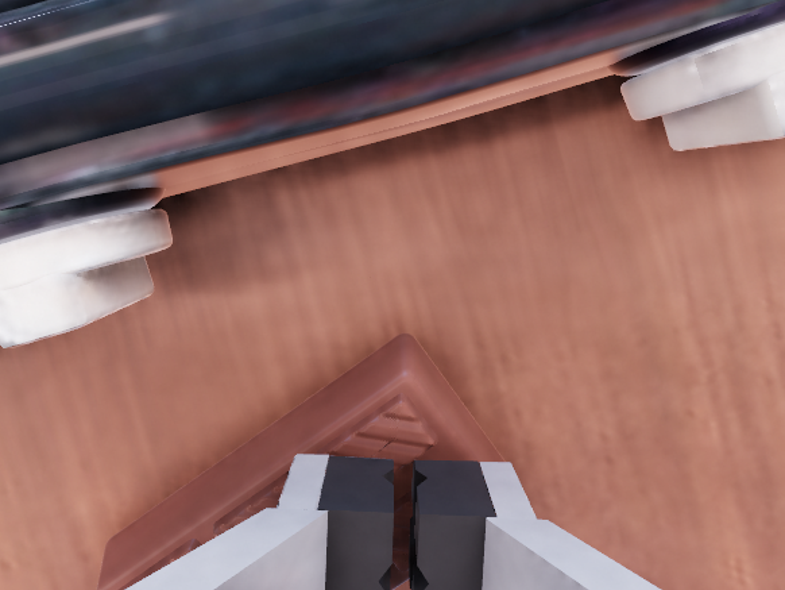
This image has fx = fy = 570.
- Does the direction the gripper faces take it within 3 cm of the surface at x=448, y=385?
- yes
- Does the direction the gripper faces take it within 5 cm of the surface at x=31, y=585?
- no
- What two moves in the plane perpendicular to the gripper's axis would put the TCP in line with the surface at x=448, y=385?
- 0.8 cm to the right and 1.5 cm up
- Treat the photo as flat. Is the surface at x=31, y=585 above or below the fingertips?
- below
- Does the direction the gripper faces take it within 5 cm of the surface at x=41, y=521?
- no
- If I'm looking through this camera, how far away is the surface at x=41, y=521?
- about 10.5 cm
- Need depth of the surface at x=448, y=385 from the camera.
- about 9.8 cm
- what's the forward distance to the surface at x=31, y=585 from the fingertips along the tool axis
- about 1.5 cm
